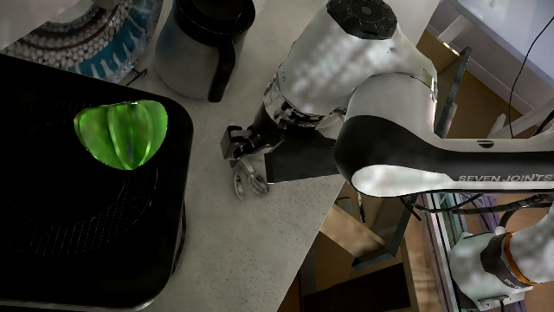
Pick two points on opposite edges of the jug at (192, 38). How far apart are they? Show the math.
True span ≈ 14.0 cm
Edge pixels: (162, 28), (240, 55)
Span in the image = sqrt((240 - 162)^2 + (55 - 28)^2) = 83 px
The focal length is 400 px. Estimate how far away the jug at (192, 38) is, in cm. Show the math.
Depth = focal length * true span / span in the image = 400 * 14.0 / 83 = 67.5 cm
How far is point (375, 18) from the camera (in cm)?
39.3
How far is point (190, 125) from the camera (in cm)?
34.2
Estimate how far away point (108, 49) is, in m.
0.682
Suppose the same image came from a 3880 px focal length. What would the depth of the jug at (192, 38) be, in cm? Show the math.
Depth = focal length * true span / span in the image = 3880 * 14.0 / 83 = 654.5 cm
